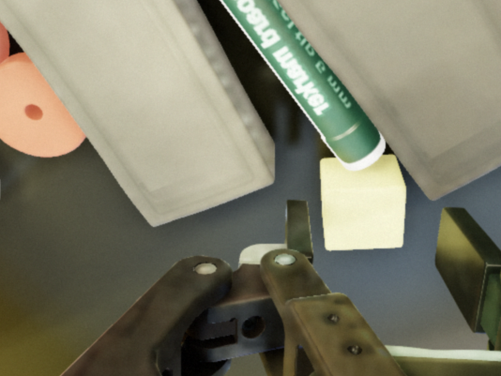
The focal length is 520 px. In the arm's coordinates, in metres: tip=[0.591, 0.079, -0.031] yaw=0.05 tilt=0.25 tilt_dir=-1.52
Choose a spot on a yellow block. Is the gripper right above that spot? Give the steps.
Yellow block: pixel (371, 203)
Spot straight below the gripper: (367, 212)
Offset right in the image ≈ 0.001 m
Offset up in the image ≈ 0.004 m
Image right, in the arm's axes = (cos(yaw), sin(yaw)) = (cos(0.05), sin(0.05)) = (0.999, 0.050)
Image up, in the arm's axes = (-sin(yaw), cos(yaw)) = (-0.050, 0.999)
Move = offset right × image right + offset up × image up = 0.001 × (0.999, 0.050) + 0.004 × (-0.050, 0.999) = (0.001, 0.004) m
Target = tip + move = (0.591, 0.079) + (0.001, 0.004) = (0.592, 0.083) m
Distance to move = √(0.001² + 0.004²) = 0.004 m
Lined up (within 0.02 m)? 0.004 < 0.02, so yes
